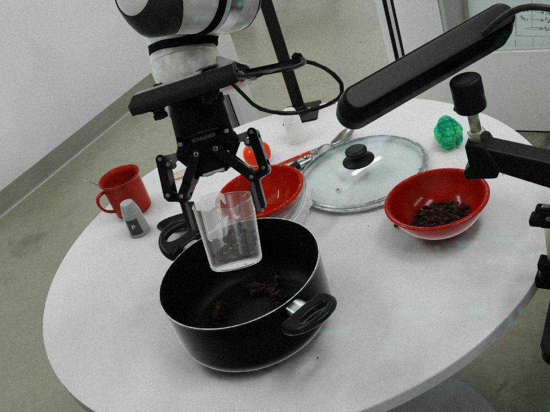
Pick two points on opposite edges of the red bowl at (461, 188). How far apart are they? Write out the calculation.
True span ~ 15.9 cm
Opposite edges: (387, 216), (489, 191)
Span in pixels = sqrt((489 - 387)**2 + (216 - 191)**2) = 105 px
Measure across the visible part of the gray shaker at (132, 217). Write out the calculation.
True span ~ 7.9 cm
Opposite edges: (124, 200), (142, 236)
Span in pixels = sqrt((142 - 124)**2 + (236 - 200)**2) = 40 px
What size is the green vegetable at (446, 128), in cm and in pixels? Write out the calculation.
True span ~ 6.2 cm
Opposite edges: (439, 118), (457, 146)
Span in pixels = sqrt((457 - 439)**2 + (146 - 118)**2) = 33 px
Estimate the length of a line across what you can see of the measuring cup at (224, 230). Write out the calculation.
True span ~ 7.2 cm
Opposite edges: (201, 237), (256, 222)
Span in pixels = sqrt((256 - 201)**2 + (237 - 222)**2) = 57 px
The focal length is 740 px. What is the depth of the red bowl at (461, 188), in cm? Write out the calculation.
Distance = focal length * true span / span in pixels = 740 * 15.9 / 105 = 112.1 cm
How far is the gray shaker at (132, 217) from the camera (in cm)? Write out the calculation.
Distance = focal length * true span / span in pixels = 740 * 7.9 / 40 = 146.2 cm
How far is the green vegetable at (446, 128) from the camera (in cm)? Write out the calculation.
Distance = focal length * true span / span in pixels = 740 * 6.2 / 33 = 139.0 cm
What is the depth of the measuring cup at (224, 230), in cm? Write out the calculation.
Distance = focal length * true span / span in pixels = 740 * 7.2 / 57 = 93.5 cm
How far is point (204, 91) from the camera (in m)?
0.862
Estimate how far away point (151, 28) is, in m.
0.824
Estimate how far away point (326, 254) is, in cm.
121.7
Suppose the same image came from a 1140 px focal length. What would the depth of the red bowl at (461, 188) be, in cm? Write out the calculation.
Distance = focal length * true span / span in pixels = 1140 * 15.9 / 105 = 172.6 cm
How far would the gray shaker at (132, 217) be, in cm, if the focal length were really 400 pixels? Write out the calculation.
Distance = focal length * true span / span in pixels = 400 * 7.9 / 40 = 79.0 cm
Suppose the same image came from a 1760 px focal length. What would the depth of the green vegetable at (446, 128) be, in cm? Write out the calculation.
Distance = focal length * true span / span in pixels = 1760 * 6.2 / 33 = 330.7 cm
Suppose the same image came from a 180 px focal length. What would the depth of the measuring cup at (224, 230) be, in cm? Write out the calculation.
Distance = focal length * true span / span in pixels = 180 * 7.2 / 57 = 22.7 cm
